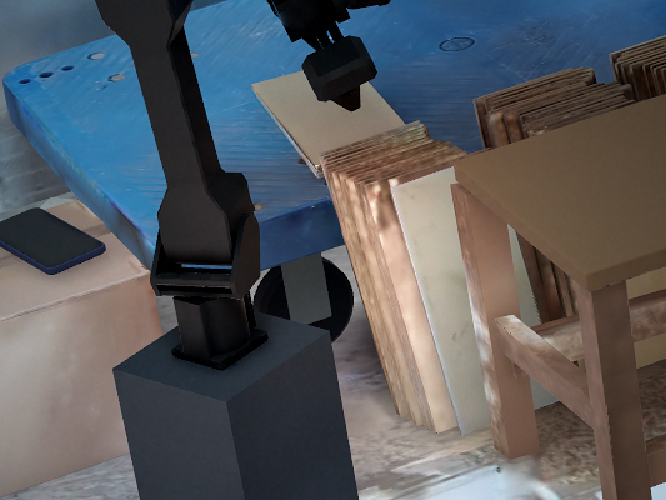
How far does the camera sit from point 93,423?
9.733ft

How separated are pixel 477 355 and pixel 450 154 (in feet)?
0.635

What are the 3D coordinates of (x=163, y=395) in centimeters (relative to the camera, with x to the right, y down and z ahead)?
(-15.1, 12.9, 272.0)

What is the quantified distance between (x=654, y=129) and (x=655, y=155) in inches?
2.06

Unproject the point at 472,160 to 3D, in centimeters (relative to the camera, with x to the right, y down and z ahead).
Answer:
(12.5, -8.0, 273.1)

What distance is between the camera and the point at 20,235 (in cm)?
301.9

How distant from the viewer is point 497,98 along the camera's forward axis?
2996 mm

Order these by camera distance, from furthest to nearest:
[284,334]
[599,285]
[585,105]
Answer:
[585,105] → [284,334] → [599,285]

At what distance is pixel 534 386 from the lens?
2946 millimetres

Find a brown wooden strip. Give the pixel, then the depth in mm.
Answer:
[385,306], 2926 mm

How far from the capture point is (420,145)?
2.951 meters

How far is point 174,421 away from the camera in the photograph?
2.726m

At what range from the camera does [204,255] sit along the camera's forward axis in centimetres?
270.3

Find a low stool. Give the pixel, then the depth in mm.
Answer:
(645, 156), 2690 mm

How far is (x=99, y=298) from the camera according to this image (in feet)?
9.578

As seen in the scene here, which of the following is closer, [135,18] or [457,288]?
[135,18]

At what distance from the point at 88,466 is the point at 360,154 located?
403 millimetres

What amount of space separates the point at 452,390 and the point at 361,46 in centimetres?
33.9

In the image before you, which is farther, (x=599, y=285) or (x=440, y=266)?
(x=440, y=266)
